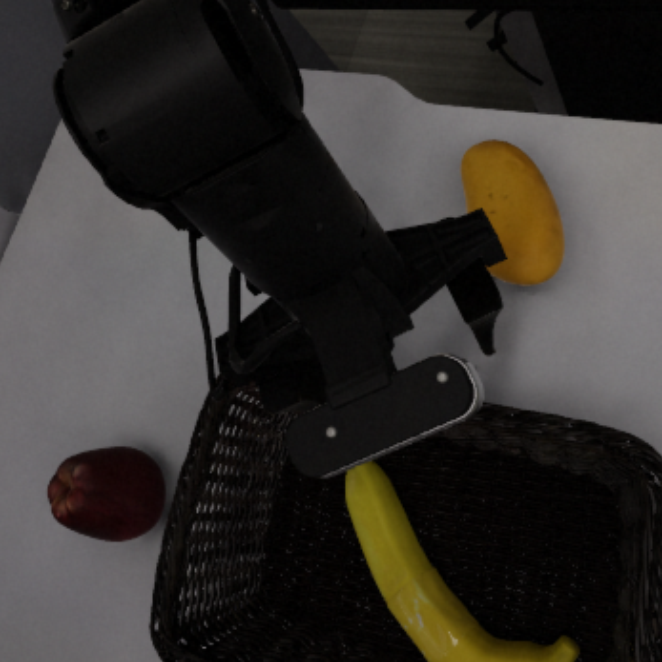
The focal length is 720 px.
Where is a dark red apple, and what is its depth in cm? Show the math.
Pixel: (123, 510)
Endpoints: (48, 494), (165, 494)
Size in pixels = 165 − 48 = 117 px
True size ≈ 8.6 cm
Depth = focal length × true size ÷ size in pixels = 720 × 8.6 ÷ 117 = 52.9 cm
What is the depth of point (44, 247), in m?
0.740
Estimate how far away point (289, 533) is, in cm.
51.4
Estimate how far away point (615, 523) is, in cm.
42.6
